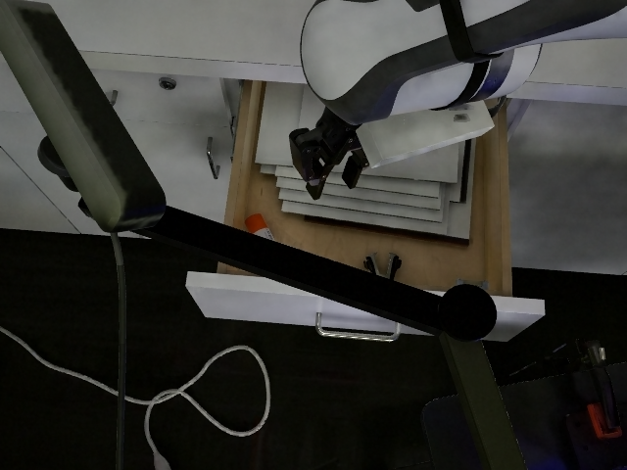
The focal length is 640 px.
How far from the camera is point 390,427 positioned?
1.483m

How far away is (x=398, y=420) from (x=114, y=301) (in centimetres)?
74.5

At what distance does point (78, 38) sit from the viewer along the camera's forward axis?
32.44 inches

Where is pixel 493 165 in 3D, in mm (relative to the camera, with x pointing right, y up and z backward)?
(244, 94, -875)

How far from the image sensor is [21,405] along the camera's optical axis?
1498 mm

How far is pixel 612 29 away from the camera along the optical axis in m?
0.300

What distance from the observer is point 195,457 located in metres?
1.458

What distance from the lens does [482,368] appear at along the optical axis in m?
0.417

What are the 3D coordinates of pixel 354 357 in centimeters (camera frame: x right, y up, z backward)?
(9.7, -29.4, -154.0)

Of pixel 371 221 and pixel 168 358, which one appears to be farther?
pixel 168 358

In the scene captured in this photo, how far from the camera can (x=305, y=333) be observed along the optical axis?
1561mm

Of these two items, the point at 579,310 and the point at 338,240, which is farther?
the point at 579,310

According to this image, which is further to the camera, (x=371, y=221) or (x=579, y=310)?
(x=579, y=310)

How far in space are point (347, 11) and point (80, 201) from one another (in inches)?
9.03

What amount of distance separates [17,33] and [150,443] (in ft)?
4.060

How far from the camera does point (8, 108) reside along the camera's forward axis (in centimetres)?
101.6

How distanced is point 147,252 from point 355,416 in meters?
0.658
